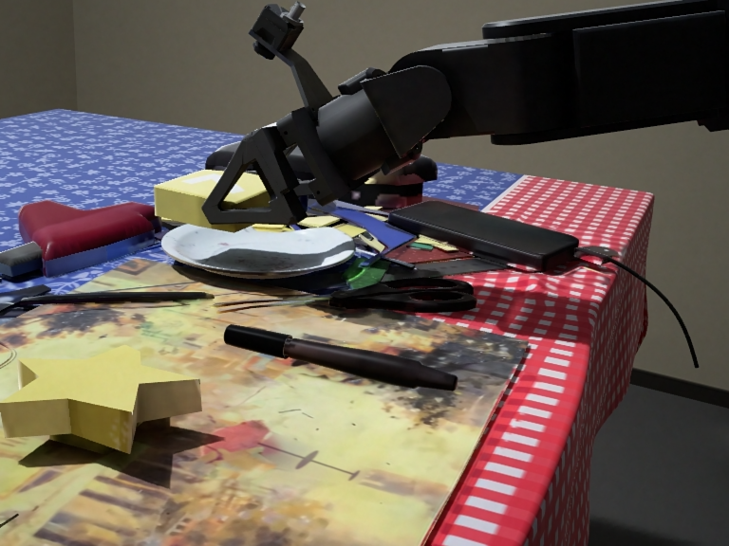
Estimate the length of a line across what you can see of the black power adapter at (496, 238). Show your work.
Real span ≈ 16.9 cm
Edges: (391, 211), (572, 258)
Apparent span = √((572 − 391)² + (258 − 211)²) = 187 px
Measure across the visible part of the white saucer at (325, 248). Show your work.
Real span ≈ 14.8 cm
Edges: (163, 250), (355, 253)
Apparent span = √((355 − 163)² + (253 − 250)²) = 192 px
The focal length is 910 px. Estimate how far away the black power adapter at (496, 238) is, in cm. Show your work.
Depth = focal length × real span ÷ apparent span = 910 × 16.9 ÷ 187 = 82.2 cm
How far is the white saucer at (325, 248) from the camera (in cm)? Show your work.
Depth = focal length × real span ÷ apparent span = 910 × 14.8 ÷ 192 = 70.1 cm
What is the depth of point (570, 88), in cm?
58.4
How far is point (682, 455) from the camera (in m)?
1.971
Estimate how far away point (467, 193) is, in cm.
100.6
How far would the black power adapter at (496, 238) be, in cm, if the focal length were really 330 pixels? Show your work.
Depth = focal length × real span ÷ apparent span = 330 × 16.9 ÷ 187 = 29.8 cm
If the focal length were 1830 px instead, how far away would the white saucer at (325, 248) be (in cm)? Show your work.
Depth = focal length × real span ÷ apparent span = 1830 × 14.8 ÷ 192 = 141.1 cm
